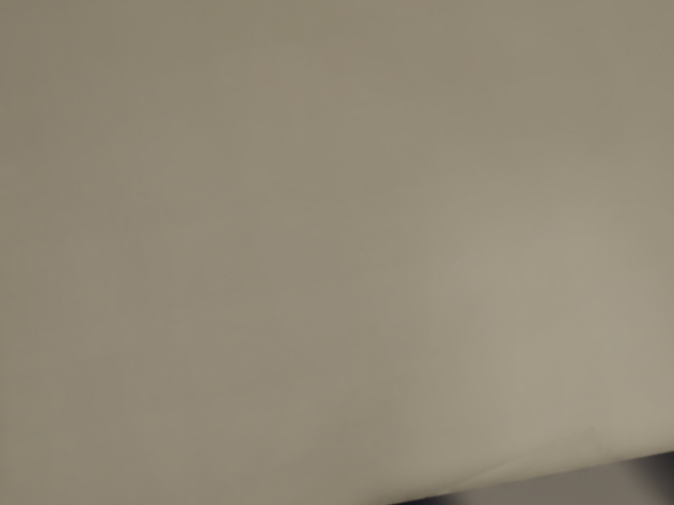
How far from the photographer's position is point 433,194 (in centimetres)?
35.8

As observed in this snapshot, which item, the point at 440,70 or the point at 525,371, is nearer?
the point at 525,371

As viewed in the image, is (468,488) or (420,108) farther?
(420,108)

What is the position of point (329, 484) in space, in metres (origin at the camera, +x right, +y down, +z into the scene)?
(-0.002, 0.058, 0.335)

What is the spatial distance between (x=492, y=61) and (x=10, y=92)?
132mm

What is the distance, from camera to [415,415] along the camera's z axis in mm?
340

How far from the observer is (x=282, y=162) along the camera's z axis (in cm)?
36.2

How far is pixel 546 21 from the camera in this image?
372 millimetres

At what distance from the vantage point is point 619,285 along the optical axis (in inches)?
13.71

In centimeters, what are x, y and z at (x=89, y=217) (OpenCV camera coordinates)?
(-6.6, -0.9, 35.9)

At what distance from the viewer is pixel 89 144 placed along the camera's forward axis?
1.200 feet

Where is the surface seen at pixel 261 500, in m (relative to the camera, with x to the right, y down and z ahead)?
(-0.019, 0.062, 0.335)

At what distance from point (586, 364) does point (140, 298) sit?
0.117 metres

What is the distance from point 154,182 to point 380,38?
74 millimetres

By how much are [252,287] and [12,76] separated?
0.091 metres

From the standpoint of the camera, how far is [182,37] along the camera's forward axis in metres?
0.375

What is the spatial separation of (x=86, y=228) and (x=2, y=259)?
2.3 cm

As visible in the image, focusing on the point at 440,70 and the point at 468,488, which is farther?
the point at 440,70

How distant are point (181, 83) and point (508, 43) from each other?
9.1cm

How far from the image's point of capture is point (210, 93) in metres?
0.369

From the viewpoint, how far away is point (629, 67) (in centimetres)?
36.7
